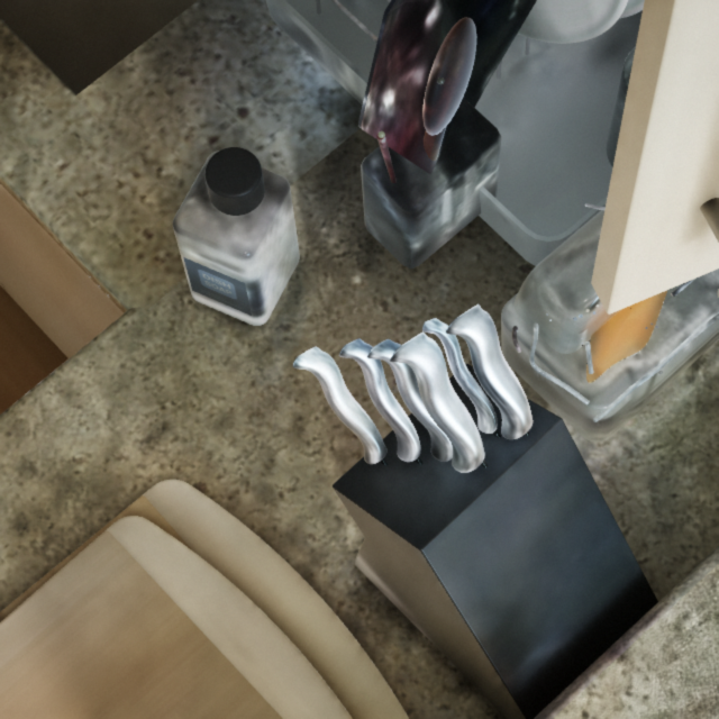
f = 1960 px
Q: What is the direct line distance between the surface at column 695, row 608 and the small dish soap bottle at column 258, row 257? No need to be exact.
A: 0.4 m
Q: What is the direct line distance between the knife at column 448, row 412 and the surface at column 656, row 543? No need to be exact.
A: 0.3 m
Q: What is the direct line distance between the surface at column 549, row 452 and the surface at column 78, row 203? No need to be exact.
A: 0.5 m
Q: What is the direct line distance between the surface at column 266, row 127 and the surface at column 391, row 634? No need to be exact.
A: 0.4 m
